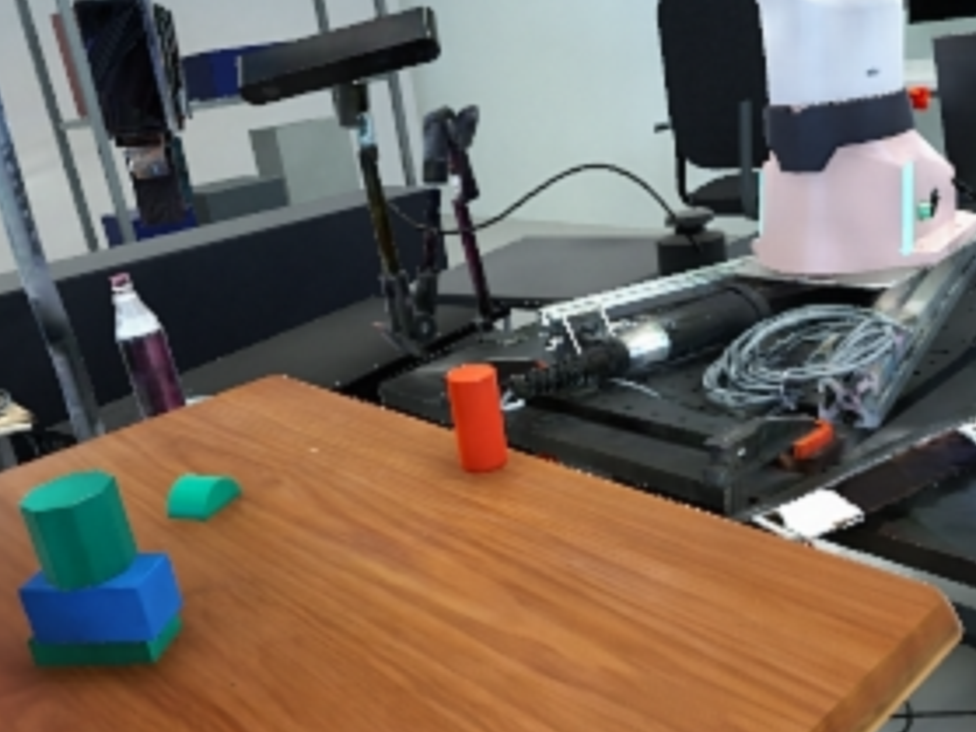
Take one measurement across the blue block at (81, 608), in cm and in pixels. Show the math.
Actual span ~ 6.6 cm
Edges: (28, 618), (177, 591)
Span in the image = sqrt((177 - 28)**2 + (618 - 591)**2) = 151 px
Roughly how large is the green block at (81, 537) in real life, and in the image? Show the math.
Actual span ~ 5.2 cm
Edges: (61, 476), (97, 584)
Span in the image = sqrt((97 - 61)**2 + (584 - 476)**2) = 114 px
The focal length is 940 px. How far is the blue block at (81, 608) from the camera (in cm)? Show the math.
Distance from the camera = focal length * actual span / span in the image = 940 * 6.6 / 151 = 41.1 cm
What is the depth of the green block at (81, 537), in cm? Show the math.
Distance from the camera = focal length * actual span / span in the image = 940 * 5.2 / 114 = 42.9 cm
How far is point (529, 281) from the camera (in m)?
1.441
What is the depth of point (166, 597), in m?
0.434
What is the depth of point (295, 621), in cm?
45.0
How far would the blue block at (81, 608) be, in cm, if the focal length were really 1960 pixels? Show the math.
Distance from the camera = focal length * actual span / span in the image = 1960 * 6.6 / 151 = 85.7 cm
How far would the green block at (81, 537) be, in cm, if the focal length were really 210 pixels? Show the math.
Distance from the camera = focal length * actual span / span in the image = 210 * 5.2 / 114 = 9.6 cm
